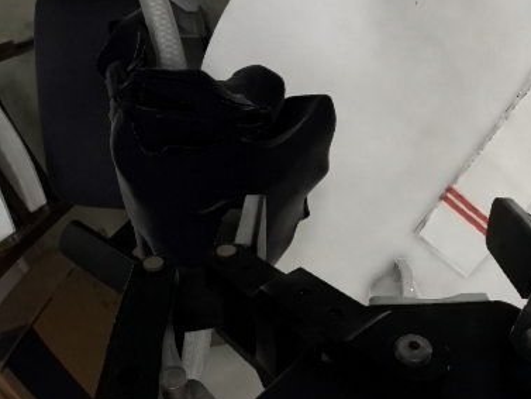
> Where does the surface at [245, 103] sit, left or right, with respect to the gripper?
left
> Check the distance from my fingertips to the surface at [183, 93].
0.134 meters
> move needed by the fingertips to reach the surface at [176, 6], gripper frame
left: 0.167 meters; up: 0.085 meters; forward: 0.357 meters
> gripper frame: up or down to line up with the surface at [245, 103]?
up
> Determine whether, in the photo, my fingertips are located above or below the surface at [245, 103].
below
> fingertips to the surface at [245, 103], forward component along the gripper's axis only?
0.119 meters
